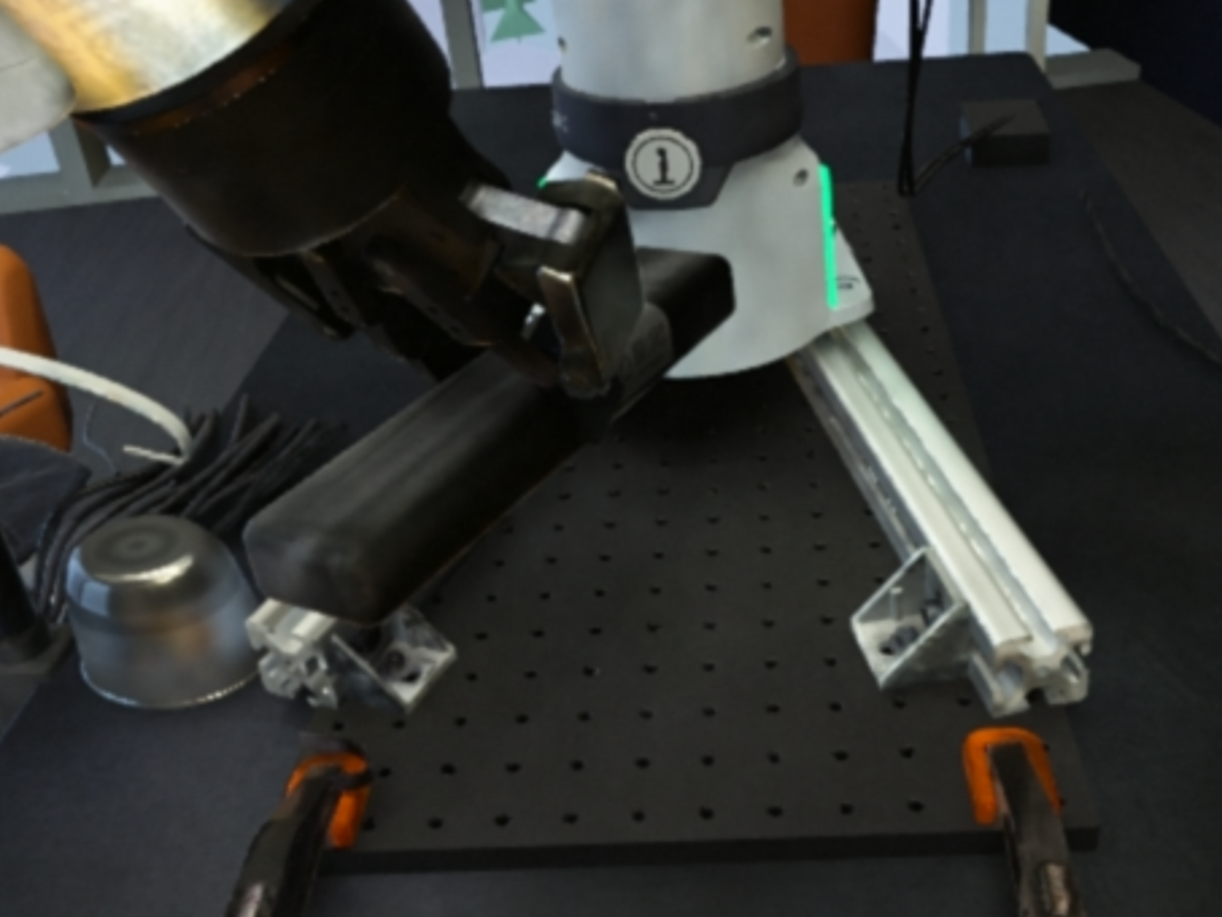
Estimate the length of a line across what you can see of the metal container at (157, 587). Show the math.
Actual size ≈ 8.8 cm
Edge pixels: (140, 515), (186, 706)
Size in the image = √((186 - 140)² + (706 - 515)²) = 196 px
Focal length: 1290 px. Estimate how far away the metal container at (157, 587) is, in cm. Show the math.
Distance = focal length × actual size / size in the image = 1290 × 8.8 / 196 = 57.9 cm
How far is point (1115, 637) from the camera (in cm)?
55.4
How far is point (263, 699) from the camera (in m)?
0.564
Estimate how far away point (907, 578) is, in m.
0.541
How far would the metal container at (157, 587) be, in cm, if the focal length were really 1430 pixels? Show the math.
Distance = focal length × actual size / size in the image = 1430 × 8.8 / 196 = 64.2 cm
